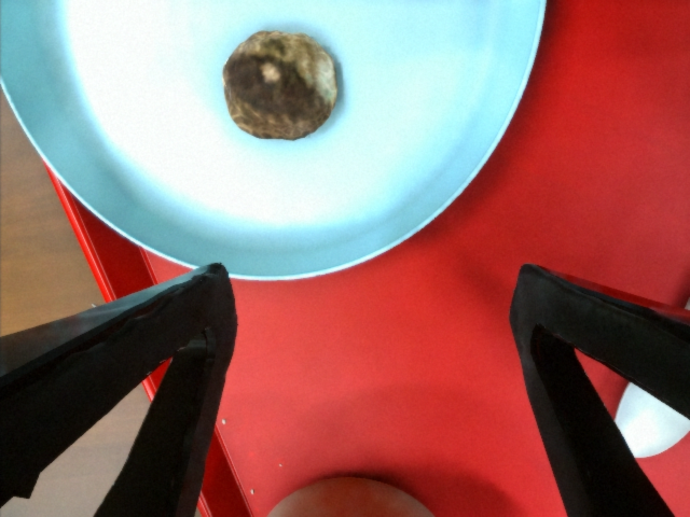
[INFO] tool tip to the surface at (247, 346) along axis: 0.07 metres
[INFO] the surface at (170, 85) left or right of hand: left
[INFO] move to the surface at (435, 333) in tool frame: right by 0.03 metres; down by 0.07 metres; forward by 0.07 metres
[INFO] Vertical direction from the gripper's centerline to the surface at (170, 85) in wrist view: up
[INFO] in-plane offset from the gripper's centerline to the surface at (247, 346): left by 0.05 metres; down by 0.08 metres
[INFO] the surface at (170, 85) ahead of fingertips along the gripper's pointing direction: 0.10 metres
